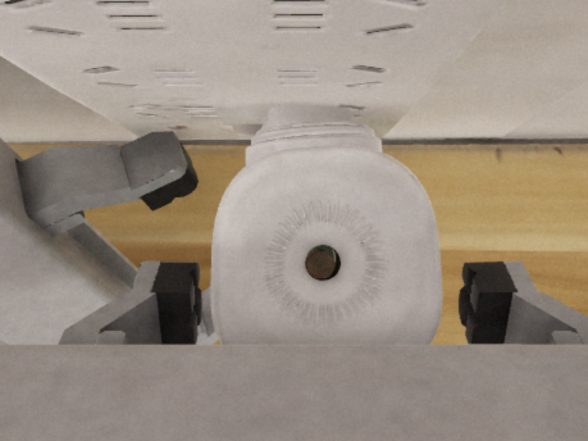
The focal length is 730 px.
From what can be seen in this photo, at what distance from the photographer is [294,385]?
0.132 m

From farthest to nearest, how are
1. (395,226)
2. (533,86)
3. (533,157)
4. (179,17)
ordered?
(533,157)
(533,86)
(395,226)
(179,17)

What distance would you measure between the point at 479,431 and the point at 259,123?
11.8 cm

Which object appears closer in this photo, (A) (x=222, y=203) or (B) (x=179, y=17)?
(B) (x=179, y=17)

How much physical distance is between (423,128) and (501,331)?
23.4 cm

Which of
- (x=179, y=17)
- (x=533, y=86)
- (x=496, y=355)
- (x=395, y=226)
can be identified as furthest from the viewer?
(x=533, y=86)

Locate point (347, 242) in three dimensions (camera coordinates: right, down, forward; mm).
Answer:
(13, 5, 175)

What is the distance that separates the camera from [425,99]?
1.073 feet

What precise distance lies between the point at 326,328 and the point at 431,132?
0.261 metres

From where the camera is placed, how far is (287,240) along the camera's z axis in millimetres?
175

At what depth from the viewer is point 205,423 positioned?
0.406ft

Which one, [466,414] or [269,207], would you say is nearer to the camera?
[466,414]

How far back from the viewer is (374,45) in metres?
0.123

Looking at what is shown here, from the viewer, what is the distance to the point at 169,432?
12.2 cm

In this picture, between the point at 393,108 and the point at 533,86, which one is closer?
the point at 393,108

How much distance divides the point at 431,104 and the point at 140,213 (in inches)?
7.42

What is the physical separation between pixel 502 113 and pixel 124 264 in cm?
19.6

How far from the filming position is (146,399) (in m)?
0.129

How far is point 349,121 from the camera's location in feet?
0.603

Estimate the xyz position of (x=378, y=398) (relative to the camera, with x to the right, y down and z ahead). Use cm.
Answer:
(1.5, 3.2, 12.9)

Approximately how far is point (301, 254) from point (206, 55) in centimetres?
6.1

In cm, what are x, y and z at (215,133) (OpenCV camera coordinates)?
(-2.5, -2.8, 23.5)

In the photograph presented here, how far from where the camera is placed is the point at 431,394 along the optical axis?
130mm
